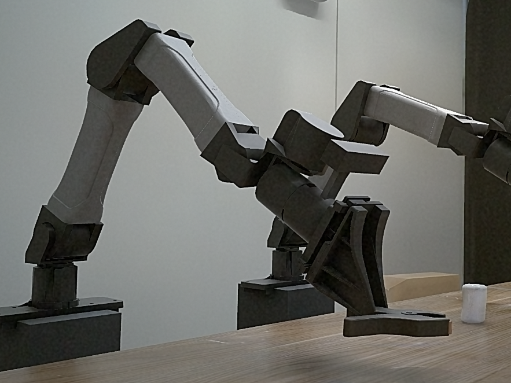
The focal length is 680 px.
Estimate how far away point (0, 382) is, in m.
0.63
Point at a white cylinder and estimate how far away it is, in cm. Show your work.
Position in the image: (472, 293)
Endpoints: (472, 323), (474, 284)
Span in the image = √((474 - 472)² + (323 - 284)²) = 39 px
Real span ≈ 5.5 cm
Distance from the camera = focal length · real span / span in the image = 680 · 5.5 / 39 = 95.9 cm
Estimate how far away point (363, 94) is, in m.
1.20
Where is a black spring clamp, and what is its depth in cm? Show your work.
Position in the image: (417, 319)
Endpoints: (343, 321), (452, 321)
Span in the image = 452 - 343 = 109 px
Real span ≈ 11.3 cm
Distance from the camera = focal length · real span / span in the image = 680 · 11.3 / 109 = 70.5 cm
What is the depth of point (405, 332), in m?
0.67
